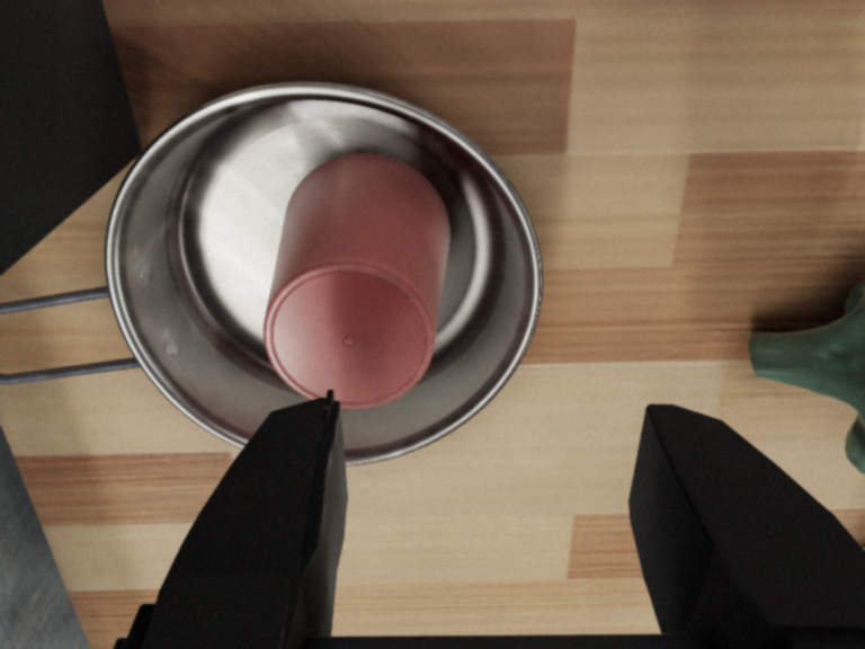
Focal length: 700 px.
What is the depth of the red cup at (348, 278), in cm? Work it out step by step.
Physical size ≈ 3.3 cm
Edge pixels: (275, 264), (441, 297)
Size in pixels = √((441 − 275)² + (297 − 264)²) = 169 px
Depth = focal length × physical size ÷ size in pixels = 700 × 3.3 ÷ 169 = 13.7 cm
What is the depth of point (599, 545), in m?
0.24
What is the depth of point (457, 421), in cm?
17.4
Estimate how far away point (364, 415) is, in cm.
19.0
